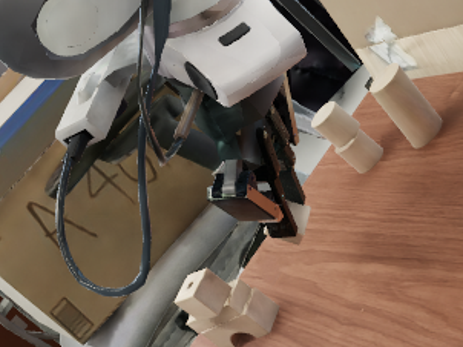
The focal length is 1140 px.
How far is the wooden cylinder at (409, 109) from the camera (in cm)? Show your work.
True size ≈ 6.7 cm
Endpoints: (380, 73), (432, 139)
Size in the image = √((432 − 380)² + (139 − 73)²) = 84 px
Distance = focal length × true size / size in the image = 1140 × 6.7 / 84 = 90.9 cm
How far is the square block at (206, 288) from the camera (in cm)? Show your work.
True size ≈ 4.1 cm
Endpoints: (192, 316), (214, 273)
Size in the image = √((214 − 192)² + (316 − 273)²) = 48 px
Distance = focal length × true size / size in the image = 1140 × 4.1 / 48 = 97.4 cm
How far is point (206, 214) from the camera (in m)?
1.862
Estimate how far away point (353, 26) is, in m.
1.103
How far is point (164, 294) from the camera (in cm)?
179.4
